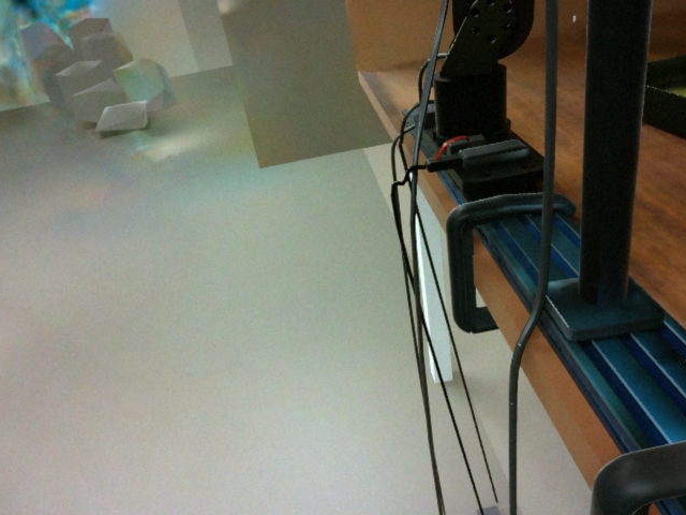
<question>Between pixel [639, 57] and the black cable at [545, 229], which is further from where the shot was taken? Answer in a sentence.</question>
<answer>Between pixel [639, 57] and the black cable at [545, 229], the one that lies farther from the camera is the black cable at [545, 229].</answer>
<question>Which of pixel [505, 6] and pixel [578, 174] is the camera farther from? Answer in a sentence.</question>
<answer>From the camera's viewpoint, the farther of pixel [505, 6] and pixel [578, 174] is pixel [578, 174].</answer>
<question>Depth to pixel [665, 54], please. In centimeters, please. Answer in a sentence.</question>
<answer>The estimated depth of pixel [665, 54] from the camera is 76.6 centimeters.</answer>
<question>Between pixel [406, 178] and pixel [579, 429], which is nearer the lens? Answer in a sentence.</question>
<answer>Pixel [579, 429] and pixel [406, 178] differ in depth, and the closer of them is pixel [579, 429].</answer>
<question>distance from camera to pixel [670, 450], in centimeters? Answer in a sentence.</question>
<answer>Pixel [670, 450] sits 19.8 centimeters from the camera.</answer>
